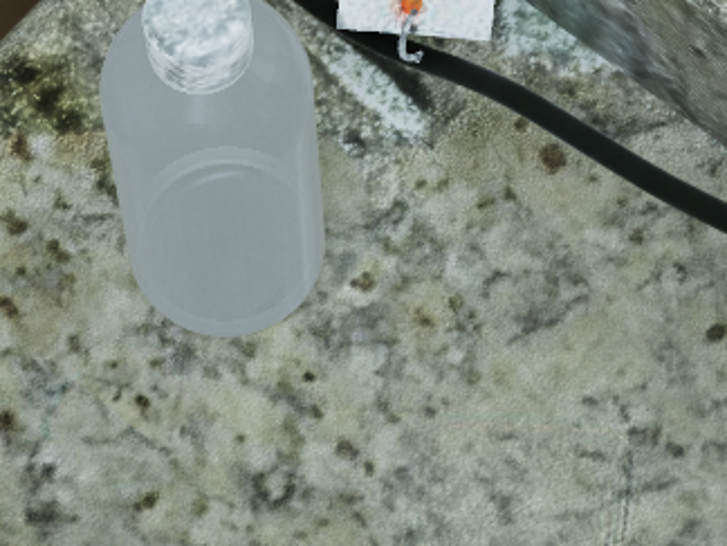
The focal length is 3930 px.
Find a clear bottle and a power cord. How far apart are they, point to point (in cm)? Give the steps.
Clear bottle: at (252, 250), depth ≈ 109.3 cm
Power cord: at (676, 196), depth ≈ 99.8 cm
Difference across the image ≈ 10.8 cm
Depth difference = 109.3 - 99.8 = 9.5 cm
Distance = sqrt(difference across the image^2 + depth difference^2) = sqrt(10.8^2 + 9.5^2) = 14.4 cm
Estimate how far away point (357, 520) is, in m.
1.126
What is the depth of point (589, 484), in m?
1.125
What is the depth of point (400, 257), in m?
1.159
